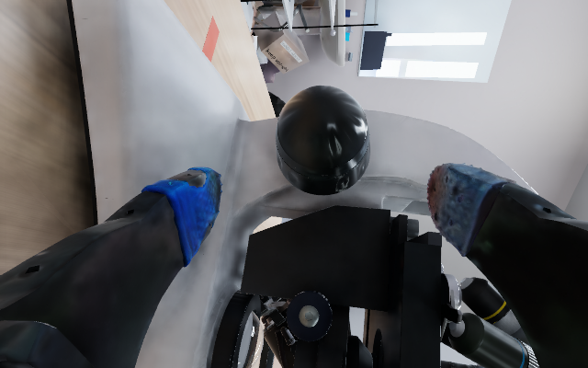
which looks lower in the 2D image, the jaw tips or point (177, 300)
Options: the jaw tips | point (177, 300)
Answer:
point (177, 300)
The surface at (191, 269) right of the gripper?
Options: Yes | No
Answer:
No
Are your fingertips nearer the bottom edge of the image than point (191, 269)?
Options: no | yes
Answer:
no
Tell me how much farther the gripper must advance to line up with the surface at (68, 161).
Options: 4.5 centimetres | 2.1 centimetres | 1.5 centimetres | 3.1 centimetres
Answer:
3.1 centimetres
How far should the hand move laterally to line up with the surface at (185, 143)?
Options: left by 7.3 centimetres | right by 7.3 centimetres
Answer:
left by 7.3 centimetres
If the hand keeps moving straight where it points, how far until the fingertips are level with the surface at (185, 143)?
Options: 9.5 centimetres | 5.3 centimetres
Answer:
5.3 centimetres
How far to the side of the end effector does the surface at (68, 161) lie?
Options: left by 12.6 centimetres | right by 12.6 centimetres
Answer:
left by 12.6 centimetres
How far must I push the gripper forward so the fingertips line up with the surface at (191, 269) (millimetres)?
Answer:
13 millimetres.
